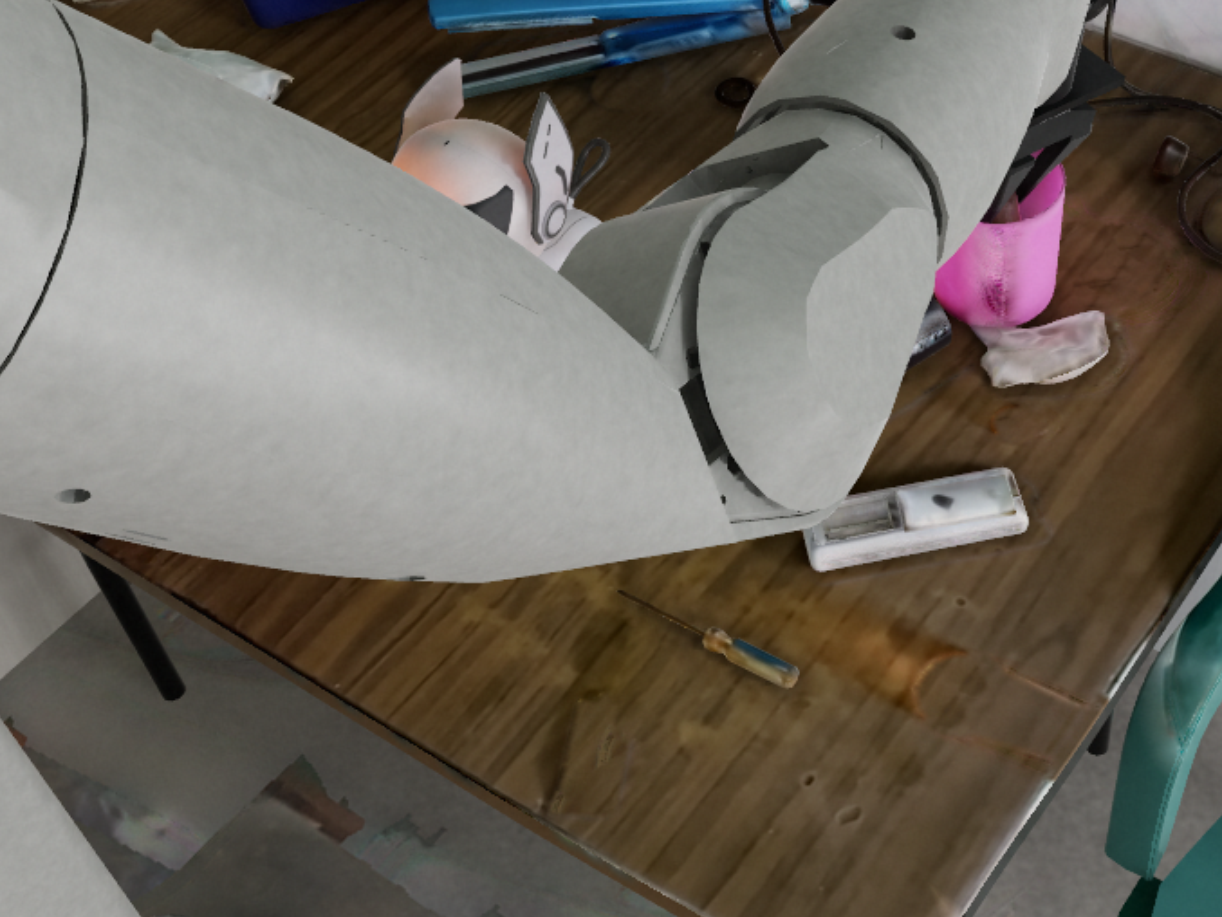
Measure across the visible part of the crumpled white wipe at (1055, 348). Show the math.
Real size ~ 7.8 cm
Edge pixels: (982, 358), (1109, 342)
Size in the image = sqrt((1109 - 982)**2 + (358 - 342)**2) = 128 px
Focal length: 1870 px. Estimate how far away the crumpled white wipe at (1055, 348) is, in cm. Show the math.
Distance = focal length * real size / size in the image = 1870 * 7.8 / 128 = 114.0 cm
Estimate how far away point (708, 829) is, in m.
0.935
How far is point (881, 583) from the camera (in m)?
1.033
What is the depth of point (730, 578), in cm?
103.8
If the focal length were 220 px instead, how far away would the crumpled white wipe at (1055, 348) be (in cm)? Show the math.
Distance = focal length * real size / size in the image = 220 * 7.8 / 128 = 13.4 cm
